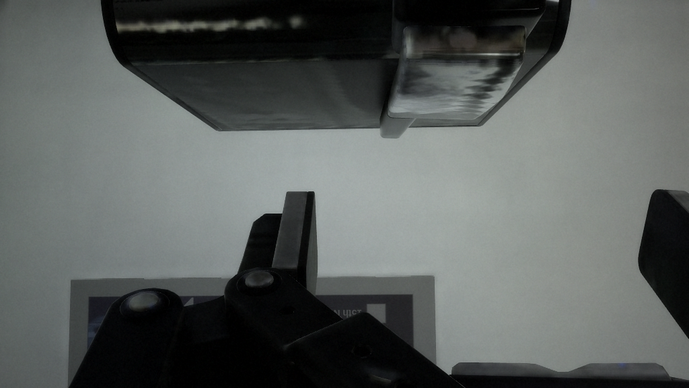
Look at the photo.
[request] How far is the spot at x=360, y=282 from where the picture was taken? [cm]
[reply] 59.3 cm
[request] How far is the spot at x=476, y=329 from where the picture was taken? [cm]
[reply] 58.9 cm
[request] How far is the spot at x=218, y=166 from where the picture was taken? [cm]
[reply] 60.7 cm
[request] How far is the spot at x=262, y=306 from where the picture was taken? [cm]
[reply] 11.0 cm
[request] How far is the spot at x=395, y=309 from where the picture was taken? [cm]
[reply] 59.0 cm
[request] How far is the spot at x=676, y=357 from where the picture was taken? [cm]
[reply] 58.3 cm
